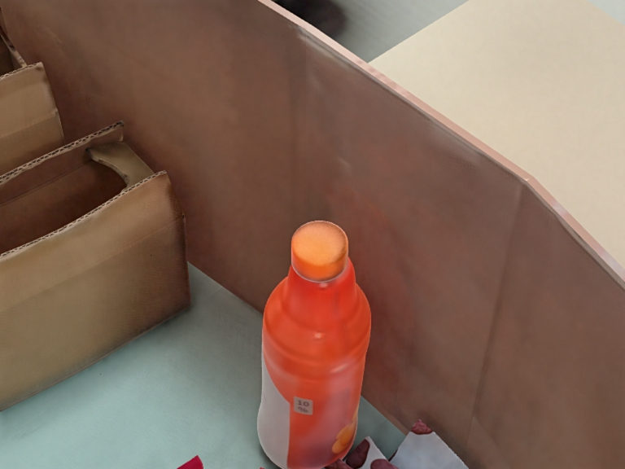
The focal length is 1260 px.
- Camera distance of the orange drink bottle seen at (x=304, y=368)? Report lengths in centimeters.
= 100.4
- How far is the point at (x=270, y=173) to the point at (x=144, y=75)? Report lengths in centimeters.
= 14.9
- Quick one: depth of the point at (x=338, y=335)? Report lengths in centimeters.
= 98.8
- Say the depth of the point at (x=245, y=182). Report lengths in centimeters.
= 110.3
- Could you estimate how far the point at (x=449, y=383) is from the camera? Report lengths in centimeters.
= 104.6
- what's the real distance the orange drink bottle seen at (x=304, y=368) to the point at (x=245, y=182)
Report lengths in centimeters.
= 18.9
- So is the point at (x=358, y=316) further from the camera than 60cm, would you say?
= yep
